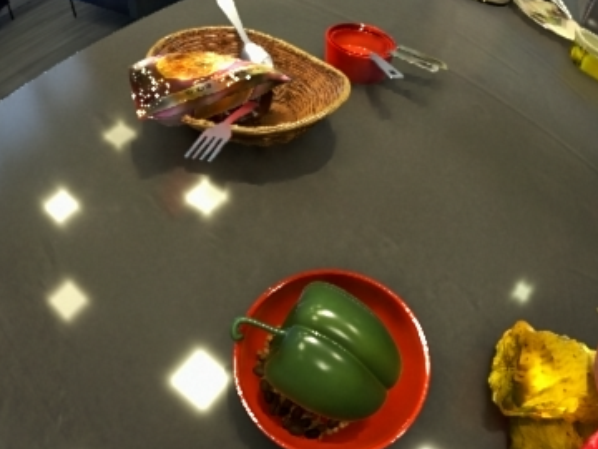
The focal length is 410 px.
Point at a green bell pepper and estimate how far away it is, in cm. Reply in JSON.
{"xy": [326, 326], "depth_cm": 22.8}
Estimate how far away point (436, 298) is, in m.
0.342
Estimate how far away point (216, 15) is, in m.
0.588
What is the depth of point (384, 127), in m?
0.452
